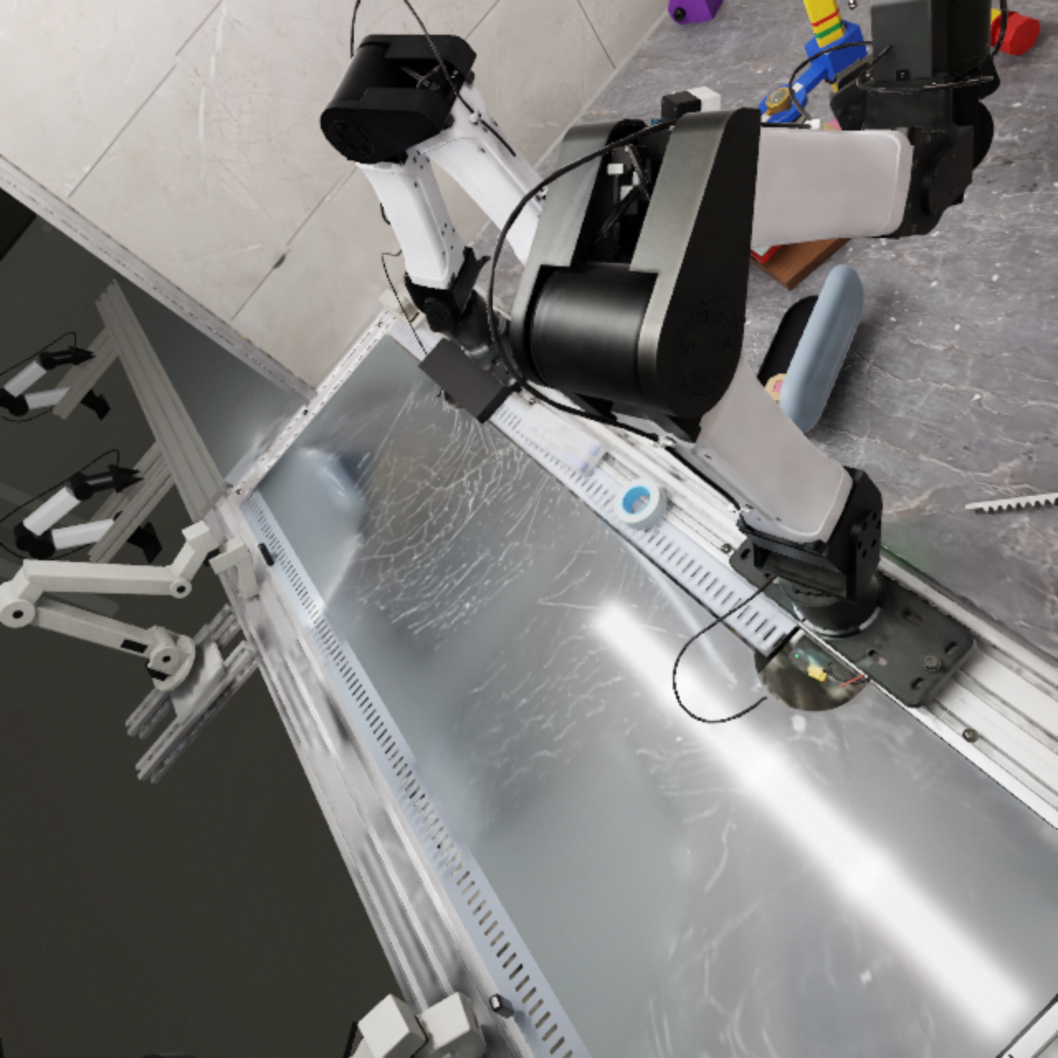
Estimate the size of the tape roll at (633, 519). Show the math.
Physical size ≈ 4.9 cm
Edge pixels: (623, 522), (657, 487)
Size in pixels = sqrt((657 - 623)^2 + (522 - 487)^2) = 49 px
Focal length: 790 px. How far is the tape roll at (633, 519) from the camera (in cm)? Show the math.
Depth = focal length * physical size / size in pixels = 790 * 4.9 / 49 = 79.0 cm
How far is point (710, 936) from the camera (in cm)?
60.6
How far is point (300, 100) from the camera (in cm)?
108.2
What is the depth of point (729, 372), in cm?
36.1
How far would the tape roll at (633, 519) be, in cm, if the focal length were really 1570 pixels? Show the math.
Depth = focal length * physical size / size in pixels = 1570 * 4.9 / 49 = 157.0 cm
